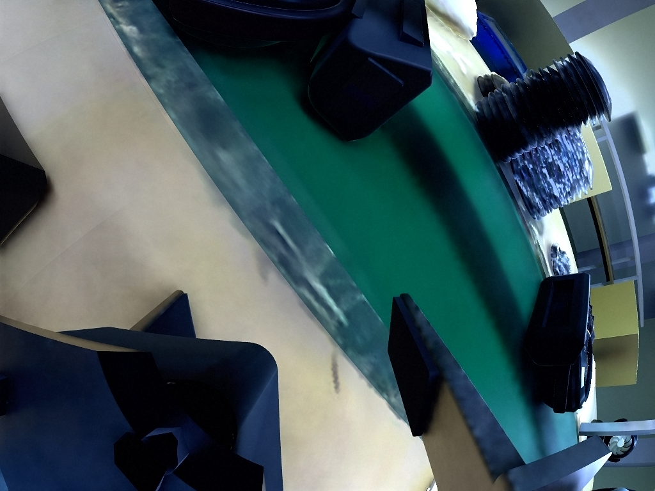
Which one is closer up, the black rounded appliance at x=560, y=346 or the point at x=256, y=327? Tell me briefly.

I'd say the point at x=256, y=327.

Which one is closer up, the point at x=578, y=313 or the point at x=377, y=401? Tell me briefly.

I'd say the point at x=377, y=401.

Which one is closer up, the point at x=478, y=383 or the point at x=242, y=105? Tell me briefly.

I'd say the point at x=242, y=105.

Which one is closer up, the point at x=389, y=261 or the point at x=305, y=233? Tell me briefly.

I'd say the point at x=305, y=233.

Distance from the point at x=478, y=383 to the black rounded appliance at x=560, y=346 (centimetres)? Roughly is fine. Tell me briefly.

Close to 18 cm.

